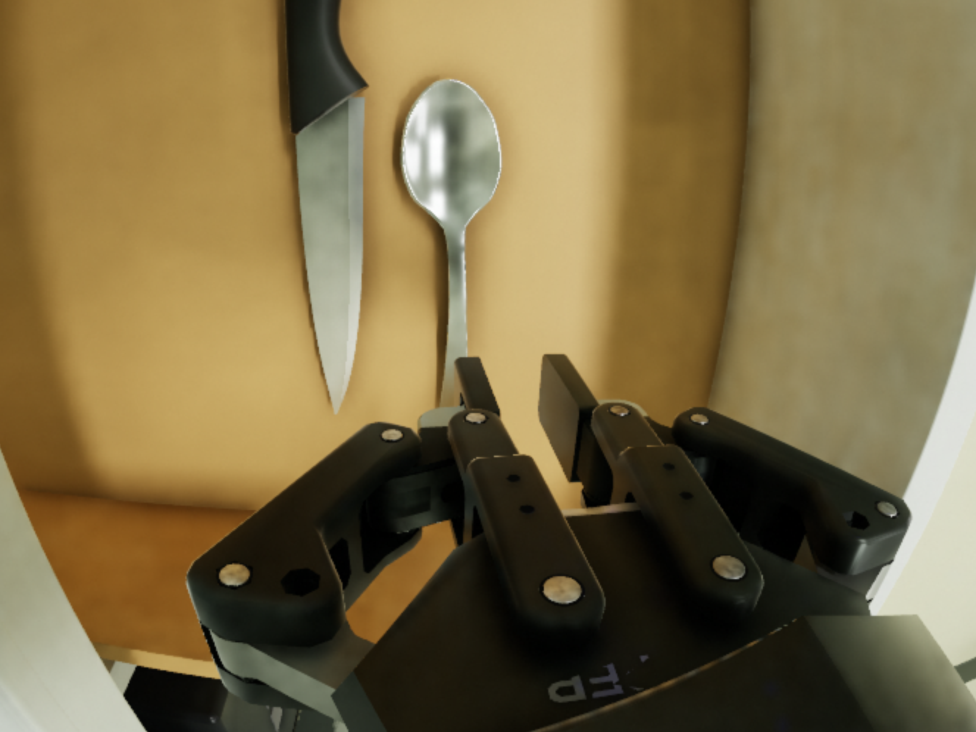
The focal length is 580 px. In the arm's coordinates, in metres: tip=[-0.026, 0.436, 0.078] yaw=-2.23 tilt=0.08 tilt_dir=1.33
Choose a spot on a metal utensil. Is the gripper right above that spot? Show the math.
Metal utensil: pixel (444, 124)
Where the gripper would land: (491, 313)
Offset right in the picture ≈ -0.018 m
Offset up in the picture ≈ 0.074 m
Picture right, in the arm's axes = (cos(yaw), sin(yaw)) = (cos(-2.23), sin(-2.23)) = (-0.612, -0.790)
Picture up, in the arm's axes = (-sin(yaw), cos(yaw)) = (0.790, -0.612)
Move = offset right * picture right + offset up * picture up = -0.018 * (-0.612, -0.790) + 0.074 * (0.790, -0.612) = (0.069, -0.031) m
Goal = tip + move = (-0.026, 0.436) + (0.069, -0.031) = (0.043, 0.405) m
Distance to move = sqrt(0.069^2 + (-0.031)^2) = 0.076 m
Lined up (within 0.02 m)? 0.076 >= 0.02, so no
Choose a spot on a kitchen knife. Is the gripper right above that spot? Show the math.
Kitchen knife: pixel (335, 133)
Where the gripper would land: (491, 313)
Offset right in the picture ≈ -0.057 m
Offset up in the picture ≈ 0.072 m
Picture right, in the arm's axes = (cos(yaw), sin(yaw)) = (cos(-2.23), sin(-2.23)) = (-0.612, -0.790)
Picture up, in the arm's axes = (-sin(yaw), cos(yaw)) = (0.790, -0.612)
Move = offset right * picture right + offset up * picture up = -0.057 * (-0.612, -0.790) + 0.072 * (0.790, -0.612) = (0.092, 0.001) m
Goal = tip + move = (-0.026, 0.436) + (0.092, 0.001) = (0.066, 0.437) m
Distance to move = sqrt(0.092^2 + 0.001^2) = 0.092 m
Lined up (within 0.02 m)? 0.092 >= 0.02, so no
